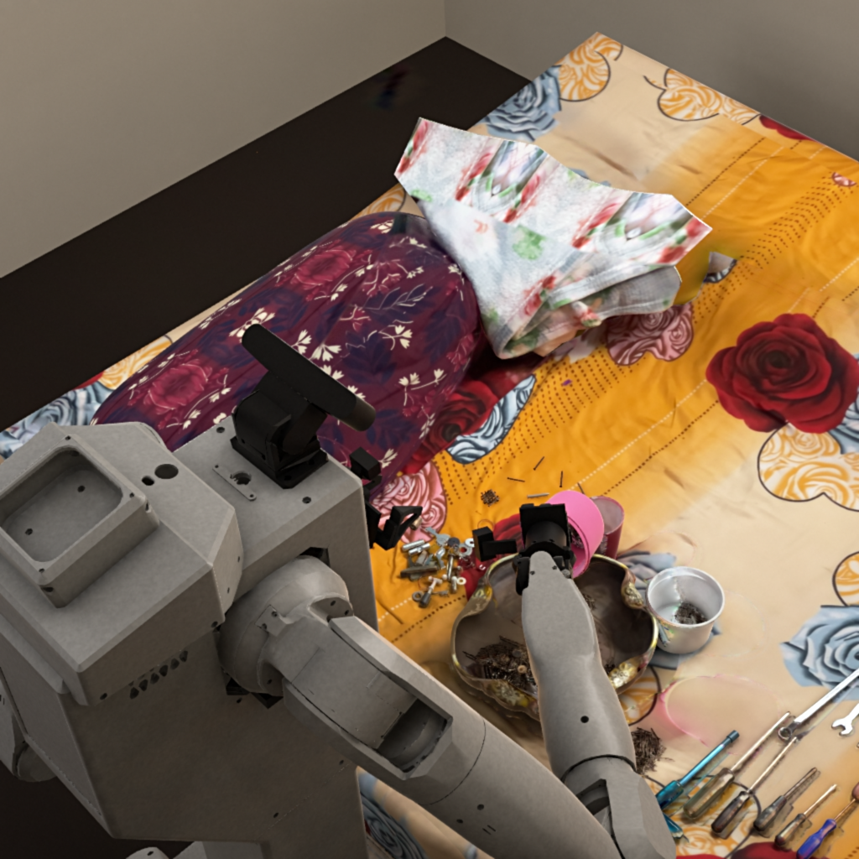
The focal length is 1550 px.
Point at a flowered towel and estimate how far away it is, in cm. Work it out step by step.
Location: (615, 252)
Edge pixels: (424, 217), (669, 307)
Apparent size = sqrt((669 - 424)**2 + (307 - 217)**2) = 261 px
Actual size ~ 46.4 cm
Distance = focal length * actual size / apparent size = 1550 * 46.4 / 261 = 275.6 cm
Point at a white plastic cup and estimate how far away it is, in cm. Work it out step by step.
Location: (705, 591)
Edge pixels: (677, 566), (697, 649)
Apparent size = sqrt((697 - 677)**2 + (649 - 566)**2) = 85 px
Actual size ~ 12.8 cm
Distance = focal length * actual size / apparent size = 1550 * 12.8 / 85 = 233.4 cm
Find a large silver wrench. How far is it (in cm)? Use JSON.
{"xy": [793, 726], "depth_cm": 223.2}
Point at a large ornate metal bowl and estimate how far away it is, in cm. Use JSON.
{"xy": [489, 615], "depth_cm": 240.2}
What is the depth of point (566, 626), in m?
1.982
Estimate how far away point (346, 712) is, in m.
1.537
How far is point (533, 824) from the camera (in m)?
1.631
